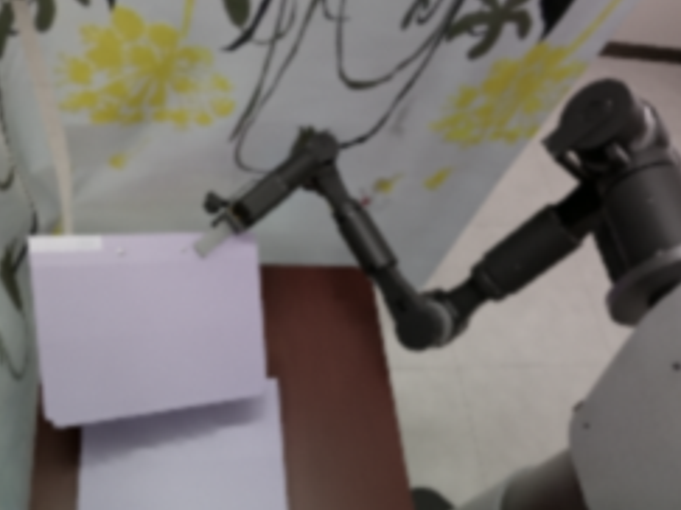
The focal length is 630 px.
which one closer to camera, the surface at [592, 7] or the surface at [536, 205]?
The surface at [592, 7].
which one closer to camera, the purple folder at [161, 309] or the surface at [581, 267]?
The purple folder at [161, 309].
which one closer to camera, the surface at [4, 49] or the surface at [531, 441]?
The surface at [4, 49].
